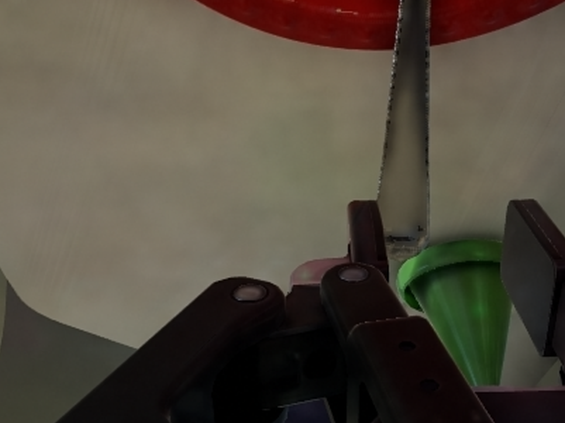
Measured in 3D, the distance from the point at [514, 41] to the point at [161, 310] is 10.3 inches.
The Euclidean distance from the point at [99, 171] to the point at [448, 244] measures 6.8 inches.
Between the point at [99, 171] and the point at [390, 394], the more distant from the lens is the point at [99, 171].
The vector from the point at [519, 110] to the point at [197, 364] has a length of 8.4 inches.
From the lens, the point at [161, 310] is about 16.8 inches away.
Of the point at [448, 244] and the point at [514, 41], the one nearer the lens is the point at [514, 41].
